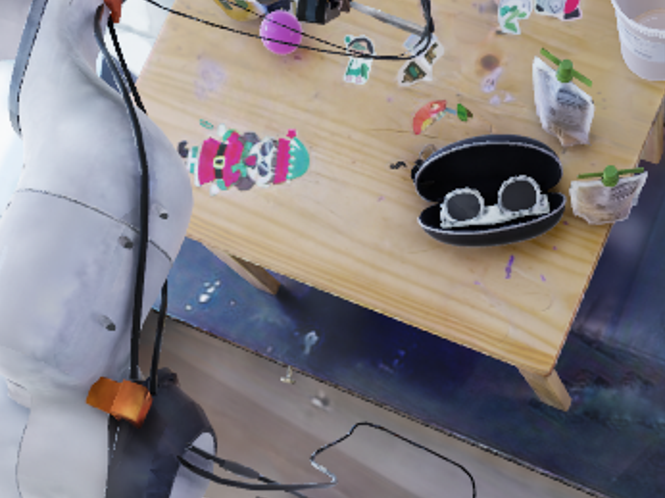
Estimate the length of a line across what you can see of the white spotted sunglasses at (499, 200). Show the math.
Actual span ≈ 11.2 cm
Edge pixels: (440, 214), (540, 192)
Apparent span = √((540 − 440)² + (214 − 192)²) = 102 px
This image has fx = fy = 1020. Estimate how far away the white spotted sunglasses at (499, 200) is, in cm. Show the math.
Distance from the camera = focal length × actual span ÷ apparent span = 1020 × 11.2 ÷ 102 = 112.0 cm
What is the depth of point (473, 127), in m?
1.170
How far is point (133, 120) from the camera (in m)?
0.643
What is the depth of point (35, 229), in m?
0.626
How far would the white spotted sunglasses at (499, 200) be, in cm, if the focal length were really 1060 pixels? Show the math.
Distance from the camera = focal length × actual span ÷ apparent span = 1060 × 11.2 ÷ 102 = 116.4 cm
